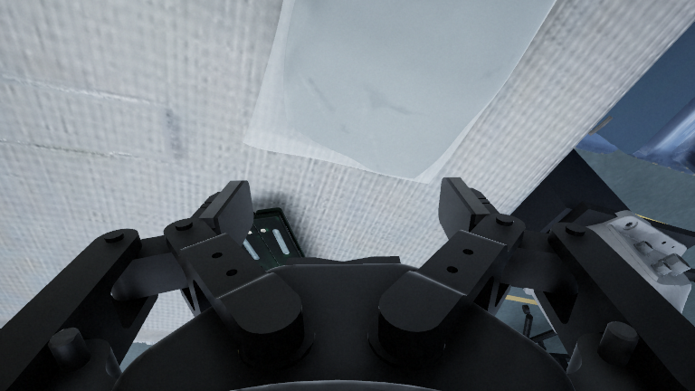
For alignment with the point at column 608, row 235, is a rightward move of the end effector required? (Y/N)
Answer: Y
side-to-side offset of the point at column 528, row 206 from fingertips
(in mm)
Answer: Right by 256 millimeters
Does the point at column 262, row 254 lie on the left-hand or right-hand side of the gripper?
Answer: Left
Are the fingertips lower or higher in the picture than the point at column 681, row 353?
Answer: Higher
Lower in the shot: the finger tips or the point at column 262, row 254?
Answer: The point at column 262, row 254
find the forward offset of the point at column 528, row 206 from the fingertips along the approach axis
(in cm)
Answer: 27.4 centimeters
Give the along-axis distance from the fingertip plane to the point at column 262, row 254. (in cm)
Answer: 17.5 centimeters
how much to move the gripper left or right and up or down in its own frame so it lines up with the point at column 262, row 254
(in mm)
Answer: Left by 96 millimeters, then down by 158 millimeters
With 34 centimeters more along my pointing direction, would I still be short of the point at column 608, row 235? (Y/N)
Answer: N
